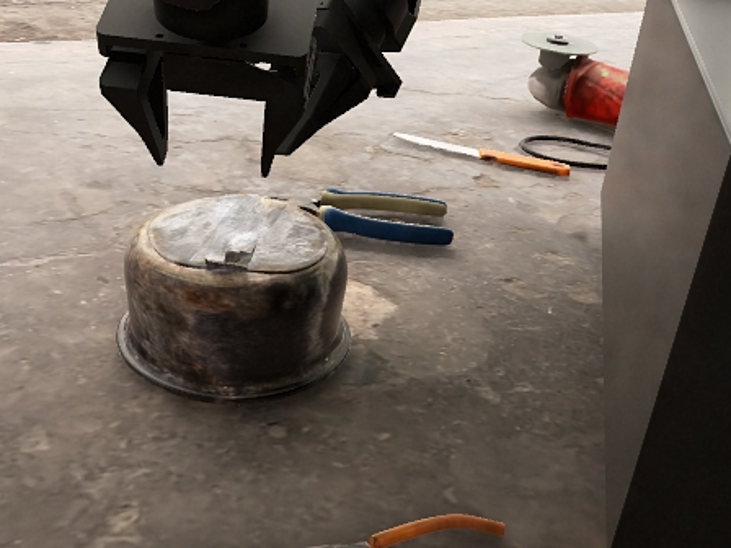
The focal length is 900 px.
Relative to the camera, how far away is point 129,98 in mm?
450

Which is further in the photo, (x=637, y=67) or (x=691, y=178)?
(x=637, y=67)

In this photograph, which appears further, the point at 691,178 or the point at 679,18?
the point at 679,18

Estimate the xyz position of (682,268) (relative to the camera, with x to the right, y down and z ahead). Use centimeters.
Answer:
(13.4, -0.2, 38.5)

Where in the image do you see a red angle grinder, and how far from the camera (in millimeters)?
[586, 88], 1153 millimeters

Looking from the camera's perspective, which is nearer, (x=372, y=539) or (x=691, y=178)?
(x=691, y=178)

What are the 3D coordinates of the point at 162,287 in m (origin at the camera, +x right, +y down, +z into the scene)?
(-0.127, 0.009, 0.562)

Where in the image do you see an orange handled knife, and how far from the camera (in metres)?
[493, 157], 1.015 metres

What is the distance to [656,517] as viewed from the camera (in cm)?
40.0

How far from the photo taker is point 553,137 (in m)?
1.097

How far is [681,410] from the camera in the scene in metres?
0.378

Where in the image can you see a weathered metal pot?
(188, 331)

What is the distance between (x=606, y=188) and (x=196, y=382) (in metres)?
0.417

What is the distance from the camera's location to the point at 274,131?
46.7 cm

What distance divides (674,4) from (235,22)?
31.4cm

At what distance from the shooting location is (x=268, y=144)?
0.481 m

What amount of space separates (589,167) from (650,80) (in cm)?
39.8

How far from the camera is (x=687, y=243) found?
0.385 metres

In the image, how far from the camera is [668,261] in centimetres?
42.3
